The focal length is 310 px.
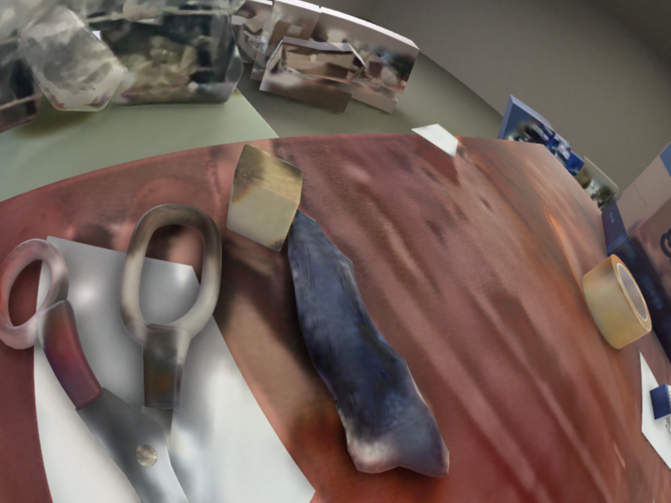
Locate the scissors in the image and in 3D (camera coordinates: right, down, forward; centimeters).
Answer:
(119,419), at (-7.5, 5.7, 7.9)

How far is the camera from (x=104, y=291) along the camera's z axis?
108mm

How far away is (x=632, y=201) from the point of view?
41.6 cm

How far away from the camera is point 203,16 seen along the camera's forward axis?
1.928 ft

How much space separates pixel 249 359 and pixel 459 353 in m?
0.115

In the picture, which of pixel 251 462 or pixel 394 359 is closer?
pixel 251 462

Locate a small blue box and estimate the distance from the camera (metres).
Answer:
(667, 406), 0.194 metres

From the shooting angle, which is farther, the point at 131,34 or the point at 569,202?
the point at 131,34

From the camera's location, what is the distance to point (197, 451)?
89mm

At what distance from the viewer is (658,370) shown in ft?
0.932

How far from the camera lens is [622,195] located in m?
0.485

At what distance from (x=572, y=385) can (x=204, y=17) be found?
3.185ft

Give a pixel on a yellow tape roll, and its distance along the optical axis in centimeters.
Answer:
(611, 300), 23.6 centimeters

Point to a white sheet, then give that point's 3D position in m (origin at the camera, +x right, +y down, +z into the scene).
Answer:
(653, 427), at (0.401, 0.220, 0.197)

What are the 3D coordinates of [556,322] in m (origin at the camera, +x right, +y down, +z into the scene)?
(0.192, 0.061, 0.220)

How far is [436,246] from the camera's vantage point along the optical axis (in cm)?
21.0

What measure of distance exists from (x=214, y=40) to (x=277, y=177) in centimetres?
79.7

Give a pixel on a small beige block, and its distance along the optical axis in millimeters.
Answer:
(257, 188), 127 millimeters

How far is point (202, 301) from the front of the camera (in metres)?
0.114

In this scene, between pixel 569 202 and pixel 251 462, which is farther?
pixel 569 202

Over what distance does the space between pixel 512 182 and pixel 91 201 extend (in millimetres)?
432

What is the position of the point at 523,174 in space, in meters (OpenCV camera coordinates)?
(0.285, -0.120, 0.404)
